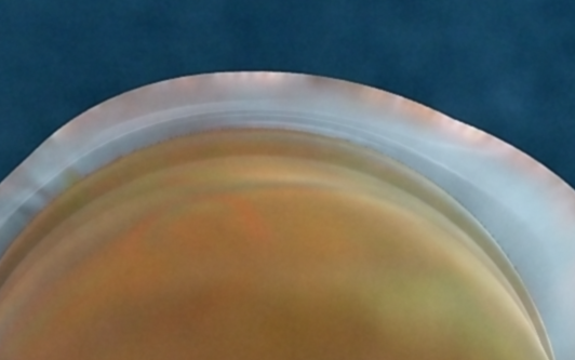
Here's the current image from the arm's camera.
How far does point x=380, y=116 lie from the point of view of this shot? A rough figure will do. 16 cm
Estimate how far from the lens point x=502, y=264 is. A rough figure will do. 16 cm
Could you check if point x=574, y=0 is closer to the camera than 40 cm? yep
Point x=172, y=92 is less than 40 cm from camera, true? yep
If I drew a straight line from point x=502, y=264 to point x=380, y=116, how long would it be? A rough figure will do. 2 cm
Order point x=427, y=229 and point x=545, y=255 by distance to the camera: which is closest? point x=427, y=229
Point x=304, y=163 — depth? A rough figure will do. 15 cm
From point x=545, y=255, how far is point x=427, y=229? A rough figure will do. 3 cm
